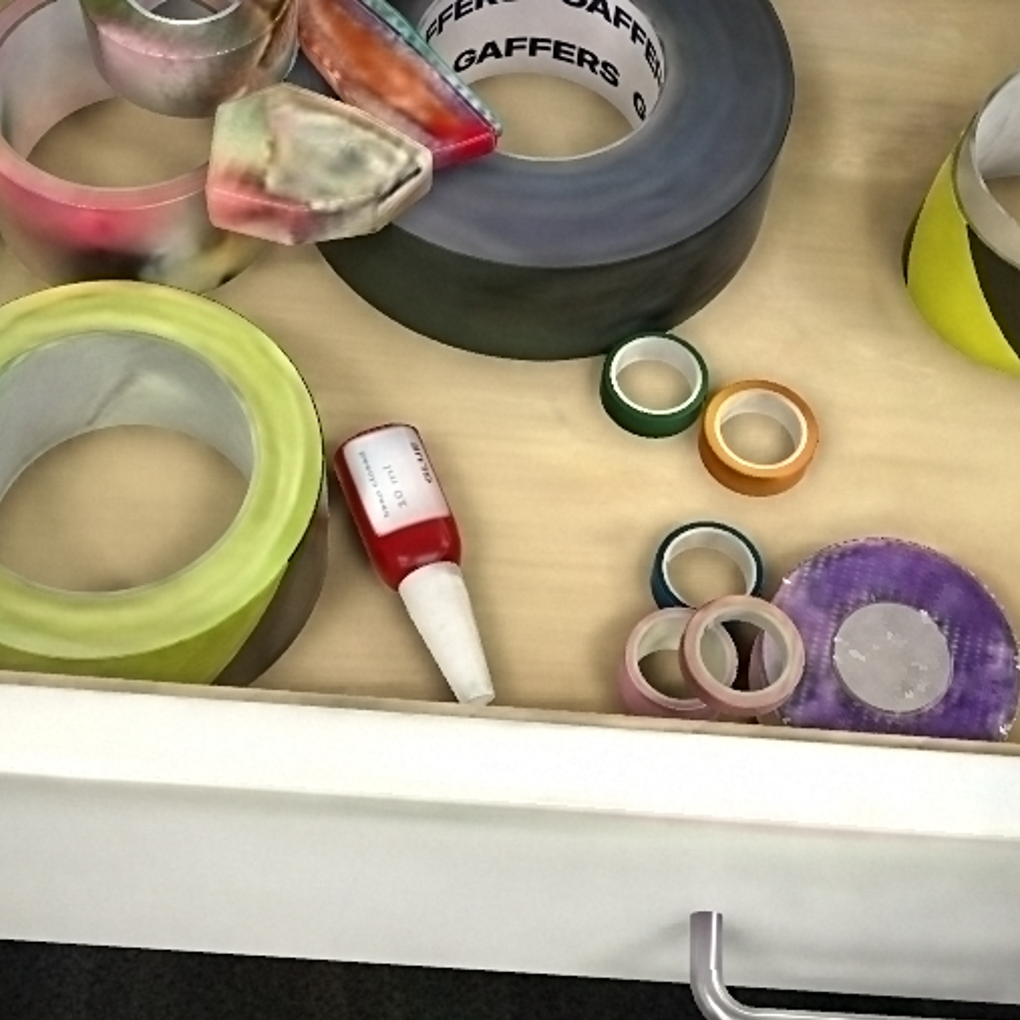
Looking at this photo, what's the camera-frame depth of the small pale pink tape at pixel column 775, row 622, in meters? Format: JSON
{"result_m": 0.480}
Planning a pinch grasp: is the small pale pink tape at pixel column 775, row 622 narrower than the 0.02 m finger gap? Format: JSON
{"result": false}
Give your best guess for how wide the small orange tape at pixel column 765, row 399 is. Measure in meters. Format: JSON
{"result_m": 0.034}
